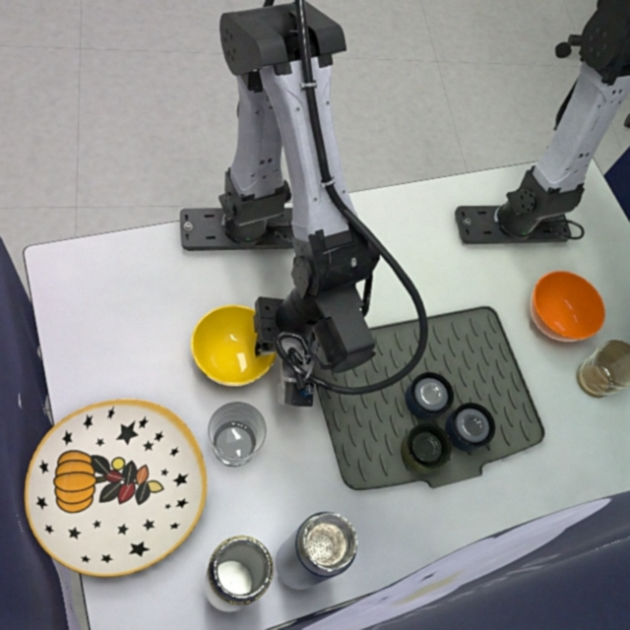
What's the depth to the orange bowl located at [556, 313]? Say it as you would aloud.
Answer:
One thousand ninety-two millimetres.
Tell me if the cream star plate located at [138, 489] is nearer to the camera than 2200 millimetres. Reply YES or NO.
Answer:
YES.
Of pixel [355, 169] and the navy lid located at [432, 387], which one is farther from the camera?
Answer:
Pixel [355, 169].
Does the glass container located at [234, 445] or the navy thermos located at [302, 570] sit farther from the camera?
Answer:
The glass container.
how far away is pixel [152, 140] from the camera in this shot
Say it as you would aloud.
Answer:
Two thousand nineteen millimetres.
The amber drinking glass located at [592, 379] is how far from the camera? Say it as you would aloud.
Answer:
One thousand six millimetres.
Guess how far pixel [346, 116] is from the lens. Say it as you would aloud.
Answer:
Two thousand one hundred eighty-eight millimetres.
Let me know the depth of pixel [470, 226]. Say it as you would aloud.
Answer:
One thousand one hundred twenty-four millimetres.
